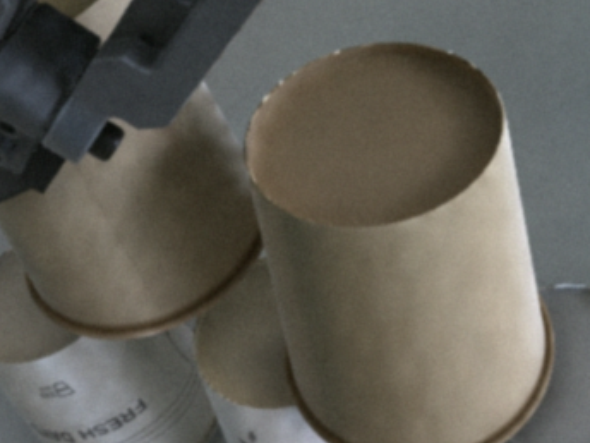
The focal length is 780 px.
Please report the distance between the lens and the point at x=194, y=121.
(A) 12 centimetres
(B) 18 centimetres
(B) 18 centimetres
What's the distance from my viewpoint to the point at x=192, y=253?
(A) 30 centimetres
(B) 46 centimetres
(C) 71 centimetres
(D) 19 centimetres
(D) 19 centimetres
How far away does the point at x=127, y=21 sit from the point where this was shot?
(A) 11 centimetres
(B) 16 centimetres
(A) 11 centimetres
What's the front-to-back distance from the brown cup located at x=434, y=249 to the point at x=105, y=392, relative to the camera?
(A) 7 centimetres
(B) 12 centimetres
(B) 12 centimetres
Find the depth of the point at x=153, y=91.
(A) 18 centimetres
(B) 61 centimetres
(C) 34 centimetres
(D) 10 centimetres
(D) 10 centimetres
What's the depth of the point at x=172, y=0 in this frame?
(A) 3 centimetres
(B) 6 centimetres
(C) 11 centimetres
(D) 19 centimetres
(C) 11 centimetres
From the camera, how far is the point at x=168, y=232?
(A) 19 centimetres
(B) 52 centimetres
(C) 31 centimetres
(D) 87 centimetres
(A) 19 centimetres
